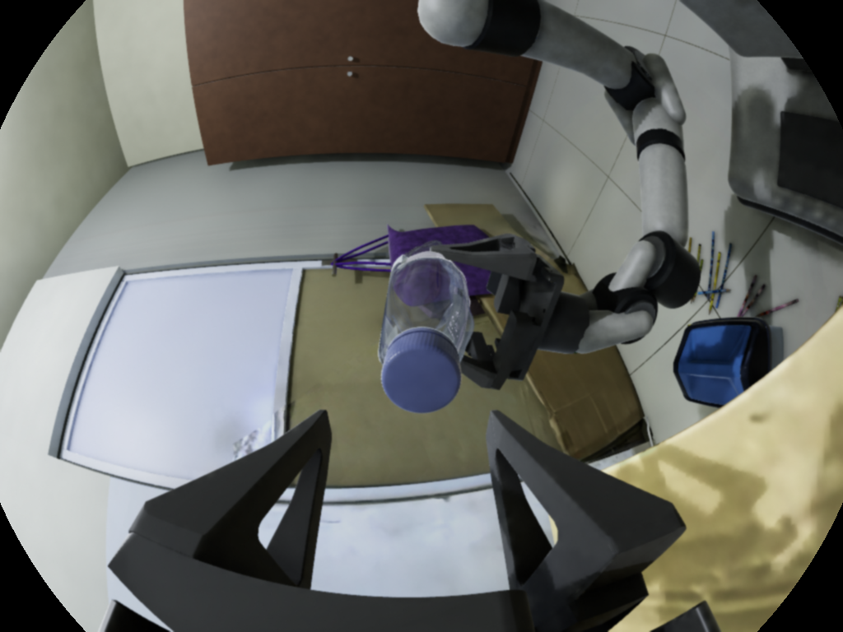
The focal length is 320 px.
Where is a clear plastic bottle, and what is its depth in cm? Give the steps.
Pixel: (415, 280)
Endpoints: (385, 304), (469, 299)
Size in the image = √((469 − 385)² + (304 − 299)²) = 84 px
Actual size ≈ 4.4 cm
Distance = focal length × actual size ÷ size in the image = 320 × 4.4 ÷ 84 = 16.8 cm
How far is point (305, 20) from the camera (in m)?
0.923
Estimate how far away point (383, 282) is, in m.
1.155
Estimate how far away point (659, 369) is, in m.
0.802
